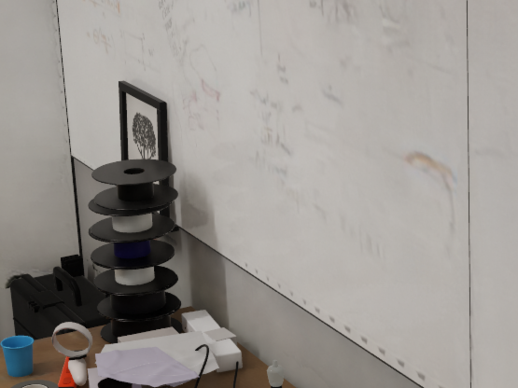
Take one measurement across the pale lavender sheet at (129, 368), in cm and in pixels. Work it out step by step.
True size ≈ 18.3 cm
Edge pixels: (98, 371), (181, 364)
Apparent size = sqrt((181 - 98)^2 + (371 - 364)^2) = 83 px
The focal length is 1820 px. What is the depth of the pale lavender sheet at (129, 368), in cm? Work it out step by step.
Distance = focal length * true size / apparent size = 1820 * 18.3 / 83 = 401.3 cm
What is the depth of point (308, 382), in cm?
404.4
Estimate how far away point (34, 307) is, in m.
4.966
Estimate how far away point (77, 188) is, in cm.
519.6
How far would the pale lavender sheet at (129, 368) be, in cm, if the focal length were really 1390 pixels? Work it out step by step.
Distance = focal length * true size / apparent size = 1390 * 18.3 / 83 = 306.5 cm
